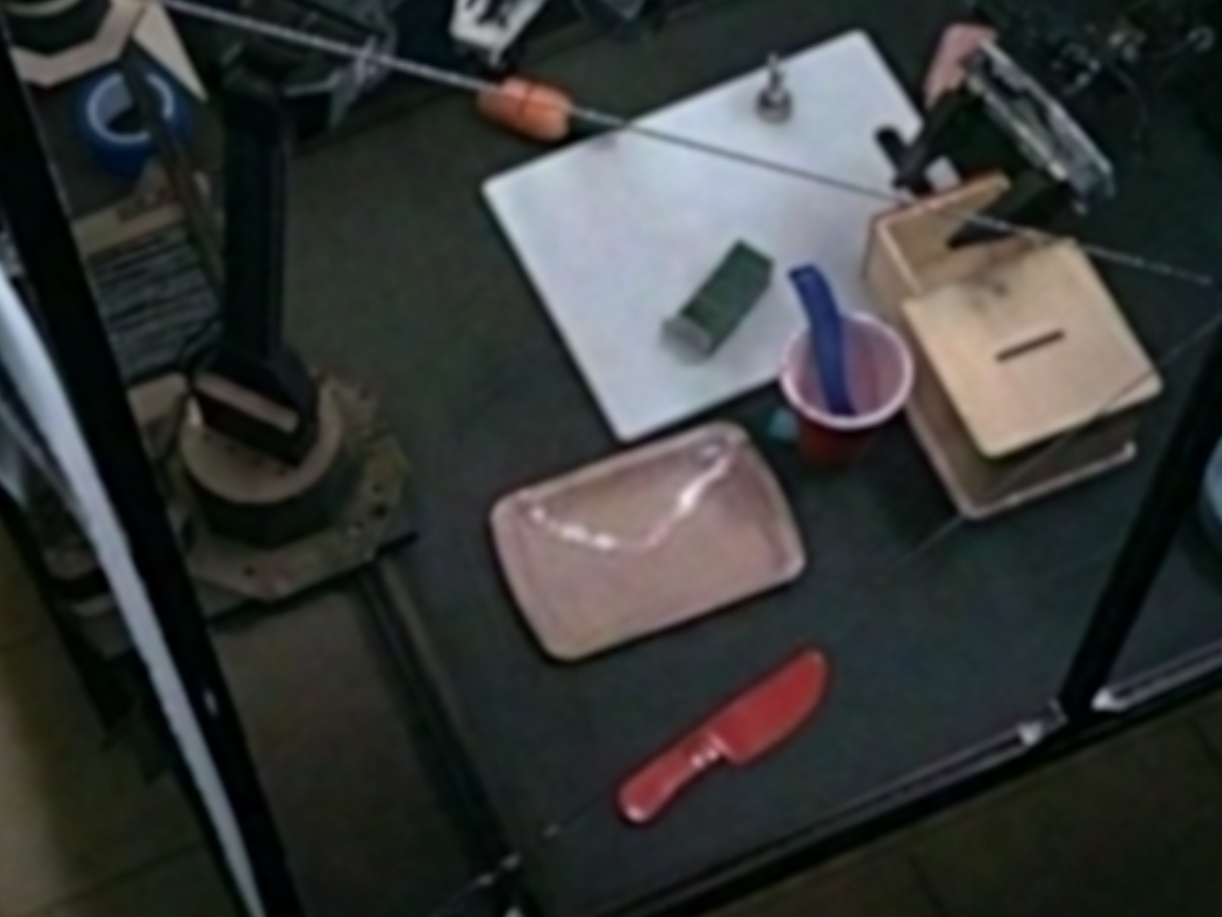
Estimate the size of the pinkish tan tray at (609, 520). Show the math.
Physical size ≈ 22.5 cm
Edges: (513, 587), (779, 491)
Apparent size = √((779 − 513)² + (587 − 491)²) = 283 px
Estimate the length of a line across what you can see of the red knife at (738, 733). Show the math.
Physical size ≈ 19.0 cm
Edges: (623, 811), (824, 675)
Apparent size = √((824 − 623)² + (811 − 675)²) = 243 px
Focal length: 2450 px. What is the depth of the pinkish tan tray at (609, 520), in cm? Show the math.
Depth = focal length × physical size ÷ apparent size = 2450 × 22.5 ÷ 283 = 194.8 cm
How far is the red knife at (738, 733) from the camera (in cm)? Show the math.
Depth = focal length × physical size ÷ apparent size = 2450 × 19.0 ÷ 243 = 191.6 cm
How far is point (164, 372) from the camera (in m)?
2.04
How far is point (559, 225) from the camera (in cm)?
206.0
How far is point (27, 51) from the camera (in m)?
2.15
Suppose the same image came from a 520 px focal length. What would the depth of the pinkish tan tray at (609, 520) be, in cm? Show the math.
Depth = focal length × physical size ÷ apparent size = 520 × 22.5 ÷ 283 = 41.3 cm
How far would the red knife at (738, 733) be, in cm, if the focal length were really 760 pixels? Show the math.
Depth = focal length × physical size ÷ apparent size = 760 × 19.0 ÷ 243 = 59.4 cm
